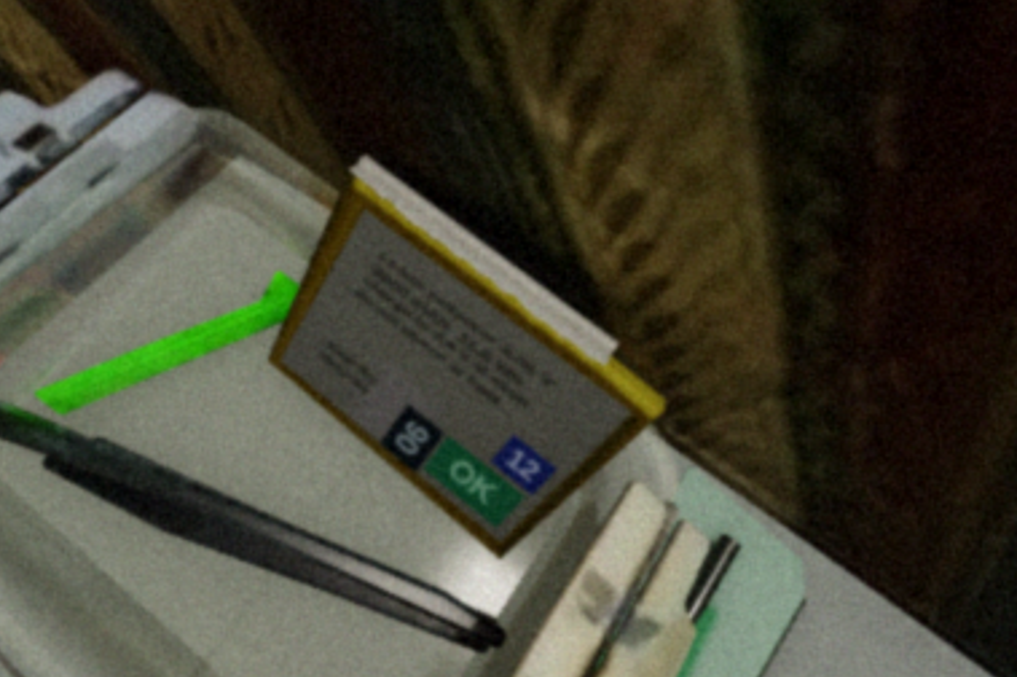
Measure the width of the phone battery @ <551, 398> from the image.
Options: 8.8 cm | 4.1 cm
8.8 cm

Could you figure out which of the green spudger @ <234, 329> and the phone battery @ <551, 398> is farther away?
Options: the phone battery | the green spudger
the green spudger

